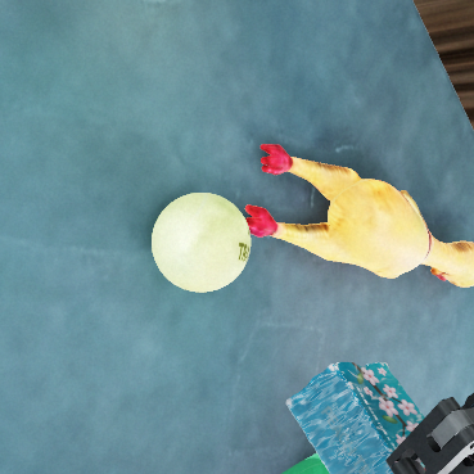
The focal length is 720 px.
The width of the yellow tennis ball is 65 millimeters.
The straight-line distance between the yellow tennis ball at (197, 226) and the yellow rubber chicken at (366, 224) is 177 millimeters.
In this image, the depth of the yellow tennis ball is roughly 448 millimeters.
